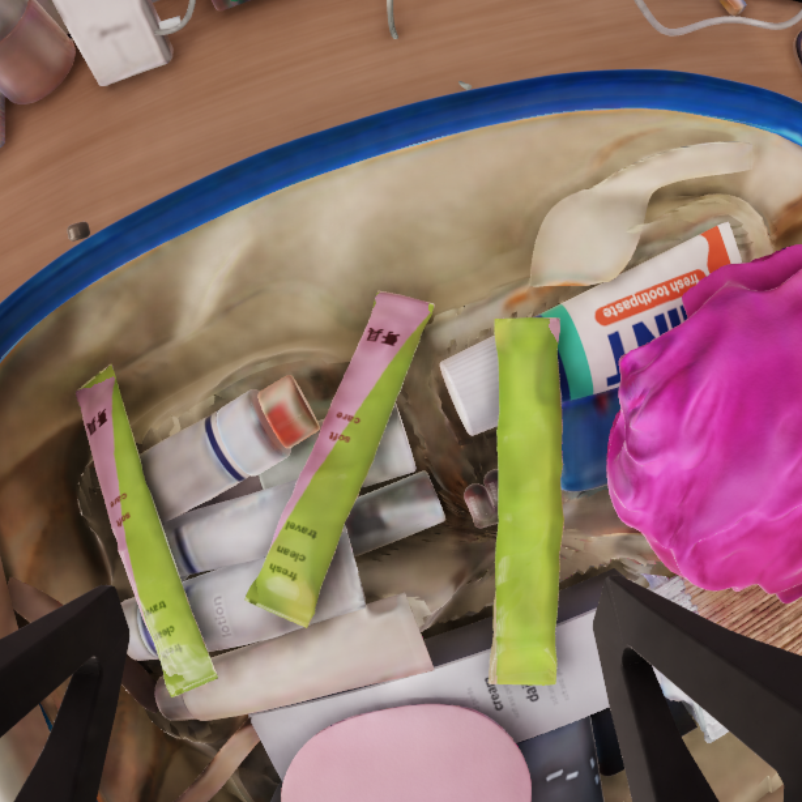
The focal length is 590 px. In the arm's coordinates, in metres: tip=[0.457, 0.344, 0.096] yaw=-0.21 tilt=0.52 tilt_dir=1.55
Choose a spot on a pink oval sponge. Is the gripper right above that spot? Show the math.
Pink oval sponge: pixel (385, 785)
Spot straight below the gripper: (395, 529)
Error right in the picture: about -0.003 m
Error up in the picture: about -0.103 m
Picture right, in the arm's axes = (cos(yaw), sin(yaw)) = (cos(-0.21), sin(-0.21)) = (0.978, -0.208)
Picture up, in the arm's axes = (-sin(yaw), cos(yaw)) = (0.208, 0.978)
Move = error right * picture right + error up * picture up = -0.003 * (0.978, -0.208) + (-0.103) * (0.208, 0.978) = (-0.024, -0.100) m
Target = tip + move = (0.457, 0.344) + (-0.024, -0.100) = (0.433, 0.244) m
Length of the move = sqrt((-0.024)^2 + (-0.100)^2) = 0.103 m
Lined up (within 0.02 m)? 0.103 >= 0.02, so no
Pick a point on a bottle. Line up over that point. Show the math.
Bottle: pixel (33, 41)
Spot straight below the gripper: (395, 529)
Error right in the picture: about -0.218 m
Error up in the picture: about 0.291 m
Picture right, in the arm's axes = (cos(yaw), sin(yaw)) = (cos(-0.21), sin(-0.21)) = (0.978, -0.208)
Picture up, in the arm's axes = (-sin(yaw), cos(yaw)) = (0.208, 0.978)
Move = error right * picture right + error up * picture up = -0.218 * (0.978, -0.208) + 0.291 * (0.208, 0.978) = (-0.153, 0.330) m
Target = tip + move = (0.457, 0.344) + (-0.153, 0.330) = (0.304, 0.674) m
Length of the move = sqrt((-0.153)^2 + 0.330^2) = 0.364 m
Already lined up (within 0.02 m)? 0.364 >= 0.02, so no
